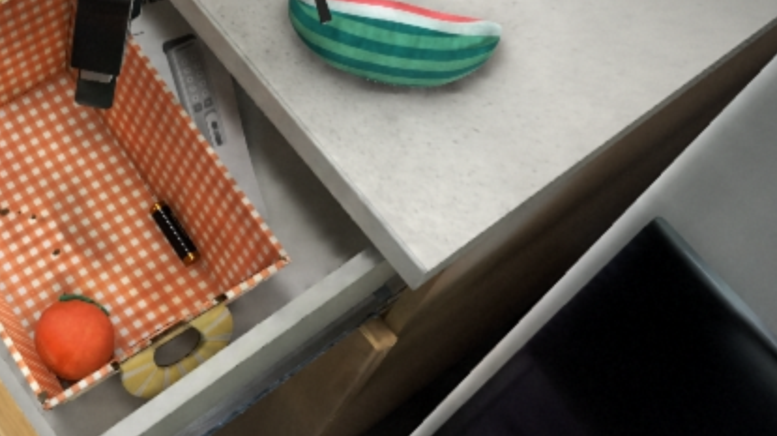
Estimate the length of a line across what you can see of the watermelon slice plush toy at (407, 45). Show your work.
True size ≈ 12.5 cm
Opposite edges: (290, 20), (484, 62)
Apparent size = √((484 - 290)² + (62 - 20)²) = 198 px
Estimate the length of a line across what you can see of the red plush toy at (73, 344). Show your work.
True size ≈ 5.5 cm
Opposite edges: (73, 293), (73, 379)
Apparent size = 379 - 293 = 86 px
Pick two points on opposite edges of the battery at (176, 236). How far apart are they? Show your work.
True size ≈ 5.1 cm
Opposite edges: (155, 204), (194, 263)
Apparent size = √((194 - 155)² + (263 - 204)²) = 71 px
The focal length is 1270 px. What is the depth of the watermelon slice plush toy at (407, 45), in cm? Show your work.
Depth = focal length × true size / apparent size = 1270 × 12.5 / 198 = 80.2 cm
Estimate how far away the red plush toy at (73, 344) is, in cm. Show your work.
Depth = focal length × true size / apparent size = 1270 × 5.5 / 86 = 81.2 cm
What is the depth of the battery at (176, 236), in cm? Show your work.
Depth = focal length × true size / apparent size = 1270 × 5.1 / 71 = 91.2 cm
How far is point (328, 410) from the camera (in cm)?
107.9
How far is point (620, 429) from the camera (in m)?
0.353
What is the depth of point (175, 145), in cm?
86.2
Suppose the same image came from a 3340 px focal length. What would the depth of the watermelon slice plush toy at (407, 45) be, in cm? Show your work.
Depth = focal length × true size / apparent size = 3340 × 12.5 / 198 = 210.9 cm
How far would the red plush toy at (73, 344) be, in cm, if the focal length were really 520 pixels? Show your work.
Depth = focal length × true size / apparent size = 520 × 5.5 / 86 = 33.3 cm
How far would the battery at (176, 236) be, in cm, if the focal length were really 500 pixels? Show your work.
Depth = focal length × true size / apparent size = 500 × 5.1 / 71 = 35.9 cm
